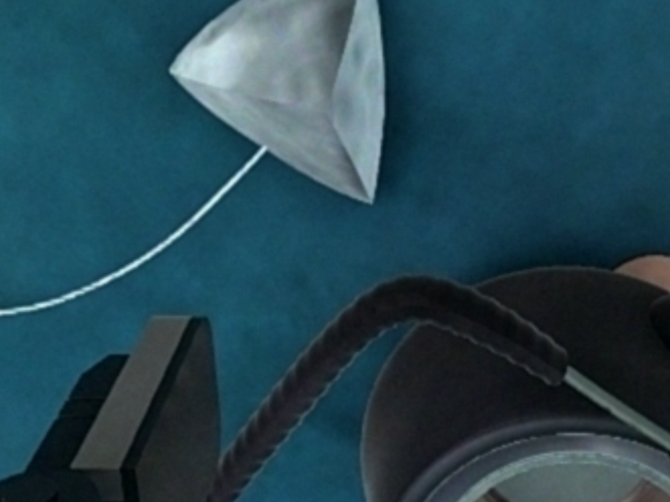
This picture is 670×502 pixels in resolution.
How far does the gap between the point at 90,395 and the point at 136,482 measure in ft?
0.078

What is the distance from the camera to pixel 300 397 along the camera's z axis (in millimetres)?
212

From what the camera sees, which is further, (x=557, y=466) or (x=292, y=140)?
(x=557, y=466)

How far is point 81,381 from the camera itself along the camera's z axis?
0.482 feet

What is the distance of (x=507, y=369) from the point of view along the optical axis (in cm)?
23.7

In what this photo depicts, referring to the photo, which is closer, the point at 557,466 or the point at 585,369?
the point at 585,369

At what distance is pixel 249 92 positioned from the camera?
245 millimetres

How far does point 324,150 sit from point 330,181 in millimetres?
20

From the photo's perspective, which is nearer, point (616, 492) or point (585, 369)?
point (585, 369)

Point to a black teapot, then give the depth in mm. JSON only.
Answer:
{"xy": [614, 332], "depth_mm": 242}

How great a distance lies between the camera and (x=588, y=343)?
239 millimetres

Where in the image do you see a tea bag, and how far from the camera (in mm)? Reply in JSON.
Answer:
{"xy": [316, 67], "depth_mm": 238}

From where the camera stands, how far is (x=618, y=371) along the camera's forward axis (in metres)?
0.231

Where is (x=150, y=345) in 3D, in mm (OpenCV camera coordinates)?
(-22, 11, 146)

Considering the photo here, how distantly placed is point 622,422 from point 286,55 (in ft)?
0.323

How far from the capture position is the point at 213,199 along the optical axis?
27.8cm

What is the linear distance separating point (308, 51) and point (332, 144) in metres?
0.019

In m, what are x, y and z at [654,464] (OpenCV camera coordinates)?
(0.062, 0.042, 0.228)

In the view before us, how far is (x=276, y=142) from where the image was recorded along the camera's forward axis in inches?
10.33
